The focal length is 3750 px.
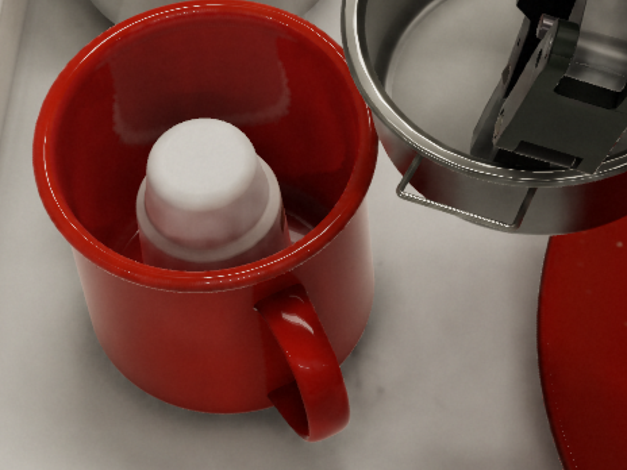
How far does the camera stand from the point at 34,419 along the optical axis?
1035mm

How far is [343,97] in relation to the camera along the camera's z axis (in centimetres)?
99.6

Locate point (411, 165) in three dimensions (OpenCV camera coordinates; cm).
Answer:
(2.4, -1.7, 90.4)

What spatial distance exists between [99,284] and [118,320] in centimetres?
1.5

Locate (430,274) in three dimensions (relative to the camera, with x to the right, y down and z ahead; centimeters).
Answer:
(3.3, 1.1, 105.1)

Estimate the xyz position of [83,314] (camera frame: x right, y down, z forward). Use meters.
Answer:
(-0.065, 0.022, 1.052)

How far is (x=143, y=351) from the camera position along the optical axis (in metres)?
1.01

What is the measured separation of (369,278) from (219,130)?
66 millimetres

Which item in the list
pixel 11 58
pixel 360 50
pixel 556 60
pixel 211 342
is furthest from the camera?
pixel 11 58

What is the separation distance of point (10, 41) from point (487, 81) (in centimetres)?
18.8

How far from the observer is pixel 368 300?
3.388 ft

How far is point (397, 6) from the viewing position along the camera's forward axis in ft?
3.16

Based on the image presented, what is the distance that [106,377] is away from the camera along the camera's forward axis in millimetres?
1041

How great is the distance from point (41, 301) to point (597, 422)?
165 millimetres

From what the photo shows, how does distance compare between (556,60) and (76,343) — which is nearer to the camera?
(556,60)

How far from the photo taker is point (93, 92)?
1.01 m

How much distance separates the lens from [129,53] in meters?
1.01

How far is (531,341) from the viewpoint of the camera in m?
1.04

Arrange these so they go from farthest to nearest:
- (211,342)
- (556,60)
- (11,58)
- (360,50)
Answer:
(11,58) > (211,342) > (360,50) > (556,60)

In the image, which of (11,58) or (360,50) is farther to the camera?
(11,58)

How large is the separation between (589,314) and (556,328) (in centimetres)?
1.2

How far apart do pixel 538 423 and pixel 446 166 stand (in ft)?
0.46

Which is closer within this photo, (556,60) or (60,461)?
(556,60)
